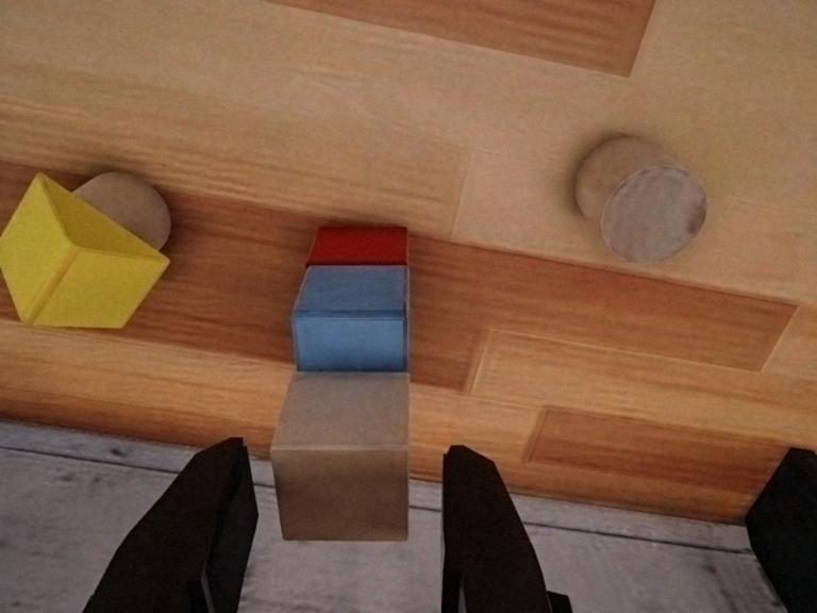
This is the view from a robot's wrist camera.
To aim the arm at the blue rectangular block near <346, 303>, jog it 1 mm left and 31 mm up.
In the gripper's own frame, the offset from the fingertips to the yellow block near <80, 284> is 71 mm left, 32 mm up and 36 mm forward.
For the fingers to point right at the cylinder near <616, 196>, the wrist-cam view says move up.
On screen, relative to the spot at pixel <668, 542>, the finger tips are higher.
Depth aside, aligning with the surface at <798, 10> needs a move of 121 mm right and 94 mm up.
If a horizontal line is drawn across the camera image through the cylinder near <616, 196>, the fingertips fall below it.
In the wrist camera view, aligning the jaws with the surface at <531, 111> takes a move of 51 mm right and 67 mm up.
